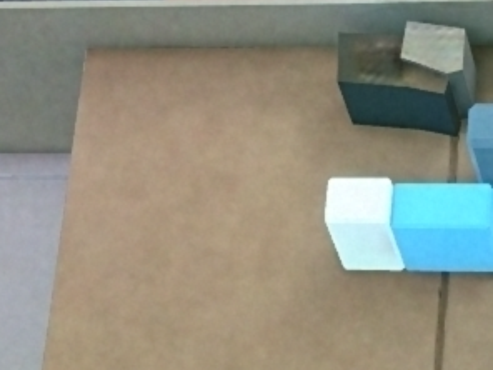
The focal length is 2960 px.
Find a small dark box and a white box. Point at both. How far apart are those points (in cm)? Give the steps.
Small dark box: at (402, 79), depth: about 183.4 cm
White box: at (348, 202), depth: about 178.9 cm
Difference in the image plane: about 8.4 cm
Depth difference = 183.4 - 178.9 = 4.5 cm
Total distance = sqrt(difference in the image plane^2 + depth difference^2) = sqrt(8.4^2 + 4.5^2) = 9.5 cm
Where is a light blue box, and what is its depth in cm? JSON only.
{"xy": [458, 212], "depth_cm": 177.4}
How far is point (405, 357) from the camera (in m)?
1.81
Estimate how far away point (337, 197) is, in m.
1.79
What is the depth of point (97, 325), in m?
1.88
